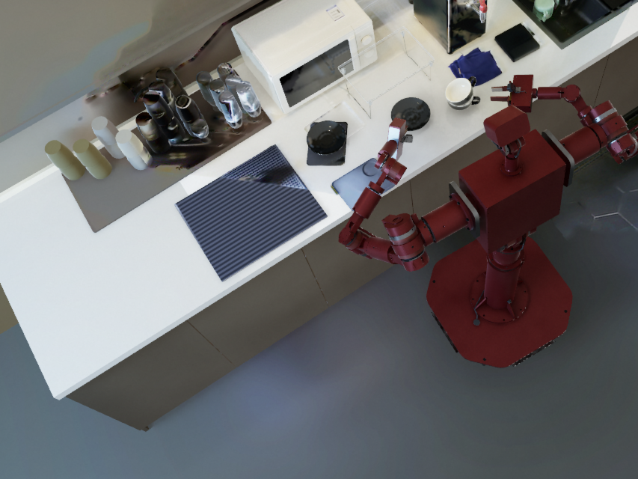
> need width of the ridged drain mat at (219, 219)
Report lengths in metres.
0.45
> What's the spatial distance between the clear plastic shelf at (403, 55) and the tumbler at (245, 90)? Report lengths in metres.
0.62
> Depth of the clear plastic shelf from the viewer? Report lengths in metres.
2.88
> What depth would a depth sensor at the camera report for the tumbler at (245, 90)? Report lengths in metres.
2.78
